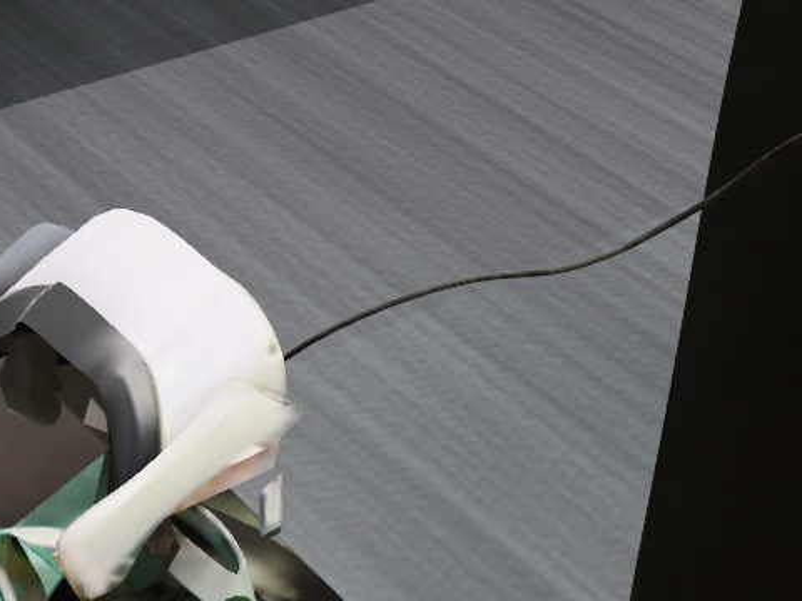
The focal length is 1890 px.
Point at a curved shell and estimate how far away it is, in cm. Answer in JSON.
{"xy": [162, 391], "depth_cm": 90.8}
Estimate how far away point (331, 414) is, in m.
2.622
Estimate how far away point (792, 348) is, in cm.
124.0
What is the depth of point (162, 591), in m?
1.071
